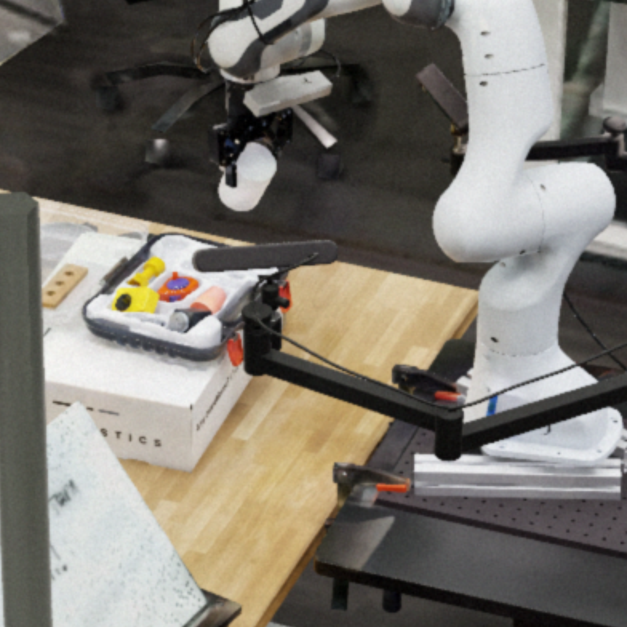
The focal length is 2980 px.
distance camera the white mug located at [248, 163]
Approximately 4.46 m
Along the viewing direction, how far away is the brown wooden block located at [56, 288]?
Approximately 4.48 m
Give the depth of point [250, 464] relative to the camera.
Approximately 4.31 m
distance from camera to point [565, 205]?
Approximately 3.94 m
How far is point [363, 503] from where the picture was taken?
Approximately 4.11 m
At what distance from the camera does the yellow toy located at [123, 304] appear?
Approximately 4.37 m
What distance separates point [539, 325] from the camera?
Approximately 4.01 m
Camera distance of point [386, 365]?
Approximately 4.55 m
